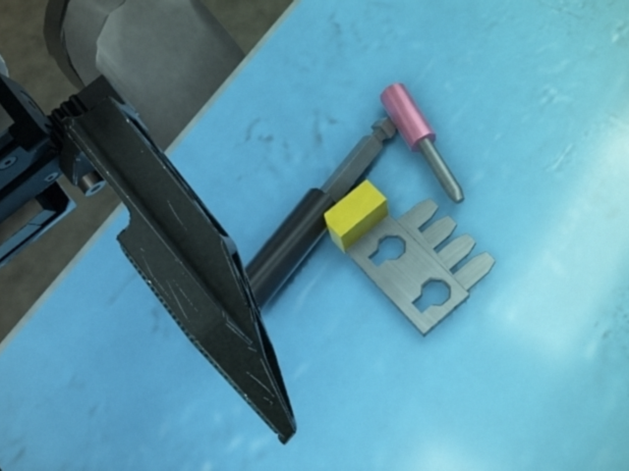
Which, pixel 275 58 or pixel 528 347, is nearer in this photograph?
pixel 528 347

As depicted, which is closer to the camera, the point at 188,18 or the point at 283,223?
the point at 283,223

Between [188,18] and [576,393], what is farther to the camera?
[188,18]

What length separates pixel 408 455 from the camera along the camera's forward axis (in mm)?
241

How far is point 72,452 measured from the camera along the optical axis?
0.259m

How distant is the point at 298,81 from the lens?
0.308 metres

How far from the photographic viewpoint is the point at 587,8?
0.985 ft

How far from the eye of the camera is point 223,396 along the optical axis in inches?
10.19

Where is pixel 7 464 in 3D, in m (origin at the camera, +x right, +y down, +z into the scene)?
(-0.112, 0.083, 0.261)

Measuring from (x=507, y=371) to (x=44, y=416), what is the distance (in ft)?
0.555

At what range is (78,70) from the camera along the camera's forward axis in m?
0.453

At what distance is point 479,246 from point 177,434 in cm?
12.9

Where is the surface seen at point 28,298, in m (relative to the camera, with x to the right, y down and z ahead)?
(-0.468, 0.104, 1.177)

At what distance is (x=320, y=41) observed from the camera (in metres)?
0.315

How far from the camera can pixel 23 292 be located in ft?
3.880

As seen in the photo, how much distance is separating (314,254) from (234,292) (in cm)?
13.4

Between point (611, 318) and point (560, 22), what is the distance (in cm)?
13.0
